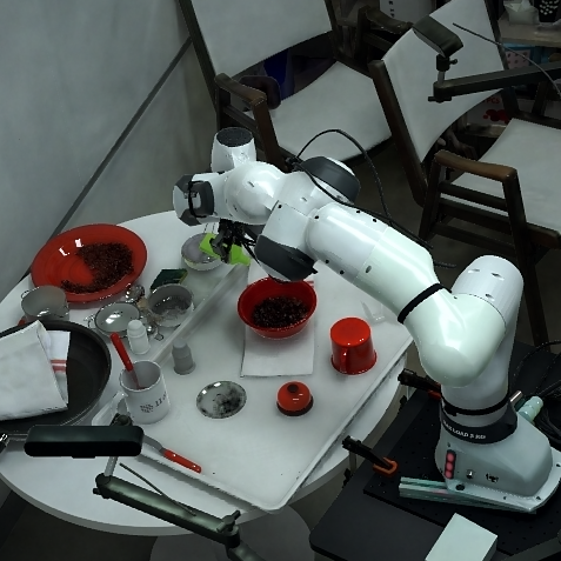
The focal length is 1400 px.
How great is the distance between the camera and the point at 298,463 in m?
2.598

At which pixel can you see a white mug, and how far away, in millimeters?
[147, 373], 2729 millimeters

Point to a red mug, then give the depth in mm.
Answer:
(352, 355), 2719 mm

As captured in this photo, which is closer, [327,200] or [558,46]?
[327,200]

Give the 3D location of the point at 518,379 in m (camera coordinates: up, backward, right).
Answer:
(-0.185, -2.615, 0.446)

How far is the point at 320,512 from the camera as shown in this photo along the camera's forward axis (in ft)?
11.250

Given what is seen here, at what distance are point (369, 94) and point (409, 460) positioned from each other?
5.737 ft

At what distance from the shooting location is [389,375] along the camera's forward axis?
274.5cm

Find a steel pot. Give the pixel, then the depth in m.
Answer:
[167, 312], 2.949 m

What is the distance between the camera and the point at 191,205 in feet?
8.384

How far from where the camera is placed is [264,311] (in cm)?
288.9

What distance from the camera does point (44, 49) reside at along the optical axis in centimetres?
327.2

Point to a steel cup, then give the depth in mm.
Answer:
(41, 296), 2972 mm

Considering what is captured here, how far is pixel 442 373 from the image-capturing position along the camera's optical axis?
7.007 feet

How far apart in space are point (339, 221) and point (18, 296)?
1088 millimetres

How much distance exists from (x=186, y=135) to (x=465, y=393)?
2.070 m

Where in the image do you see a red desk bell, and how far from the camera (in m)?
(291,394), 2.679 m

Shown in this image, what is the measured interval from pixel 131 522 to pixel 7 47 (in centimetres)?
116.9

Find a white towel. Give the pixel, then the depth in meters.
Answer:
(15, 366), 2.762 meters

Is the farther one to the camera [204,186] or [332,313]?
[332,313]

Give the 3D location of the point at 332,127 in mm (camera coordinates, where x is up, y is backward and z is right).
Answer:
(432, -3943, 146)

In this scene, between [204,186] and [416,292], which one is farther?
[204,186]

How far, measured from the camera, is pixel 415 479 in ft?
7.935
